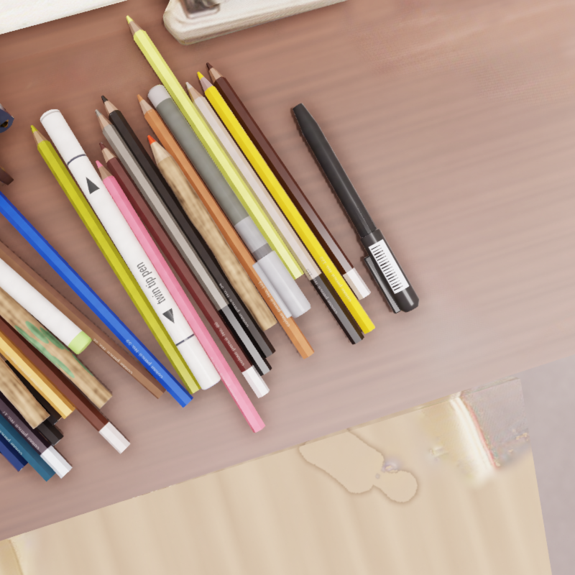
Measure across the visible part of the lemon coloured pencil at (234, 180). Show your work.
Physical size ≈ 16.6 cm
Endpoints: (126, 15), (298, 277)
Size in the image = √((298 - 126)² + (277 - 15)²) = 313 px
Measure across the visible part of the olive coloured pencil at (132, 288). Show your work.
Physical size ≈ 16.4 cm
Endpoints: (31, 125), (196, 390)
Size in the image = √((196 - 31)² + (390 - 125)²) = 312 px
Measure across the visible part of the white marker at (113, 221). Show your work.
Physical size ≈ 11.1 cm
Endpoints: (75, 157), (185, 340)
Size in the image = √((185 - 75)² + (340 - 157)²) = 214 px
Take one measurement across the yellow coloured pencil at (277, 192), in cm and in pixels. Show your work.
Physical size ≈ 16.6 cm
Endpoints: (197, 71), (370, 331)
Size in the image = √((370 - 197)² + (331 - 71)²) = 312 px
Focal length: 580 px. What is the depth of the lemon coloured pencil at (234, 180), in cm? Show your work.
Distance = focal length · physical size / size in the image = 580 · 16.6 / 313 = 30.8 cm
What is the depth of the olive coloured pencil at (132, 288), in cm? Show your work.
Distance = focal length · physical size / size in the image = 580 · 16.4 / 312 = 30.5 cm
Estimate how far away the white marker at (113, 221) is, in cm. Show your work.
Distance = focal length · physical size / size in the image = 580 · 11.1 / 214 = 30.1 cm
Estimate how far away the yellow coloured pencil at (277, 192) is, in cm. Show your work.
Distance = focal length · physical size / size in the image = 580 · 16.6 / 312 = 30.9 cm
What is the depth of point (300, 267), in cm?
30.7
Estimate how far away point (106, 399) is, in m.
0.296
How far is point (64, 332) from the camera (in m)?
0.295
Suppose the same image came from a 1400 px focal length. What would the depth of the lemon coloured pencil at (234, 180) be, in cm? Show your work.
Distance = focal length · physical size / size in the image = 1400 · 16.6 / 313 = 74.2 cm
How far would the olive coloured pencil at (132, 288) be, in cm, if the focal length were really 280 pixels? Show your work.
Distance = focal length · physical size / size in the image = 280 · 16.4 / 312 = 14.7 cm
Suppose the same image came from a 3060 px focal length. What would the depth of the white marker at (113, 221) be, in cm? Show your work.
Distance = focal length · physical size / size in the image = 3060 · 11.1 / 214 = 158.7 cm
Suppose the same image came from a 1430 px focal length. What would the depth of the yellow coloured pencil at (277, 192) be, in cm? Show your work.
Distance = focal length · physical size / size in the image = 1430 · 16.6 / 312 = 76.1 cm
